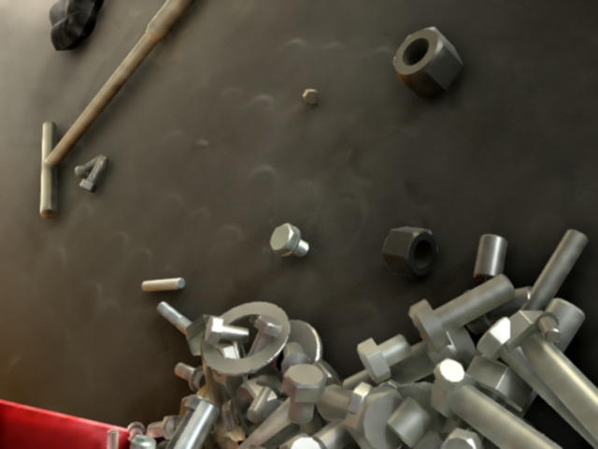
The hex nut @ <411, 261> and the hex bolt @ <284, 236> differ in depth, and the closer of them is the hex nut.
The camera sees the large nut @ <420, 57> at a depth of 0.21 metres.
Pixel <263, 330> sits 0.19 metres from the camera.
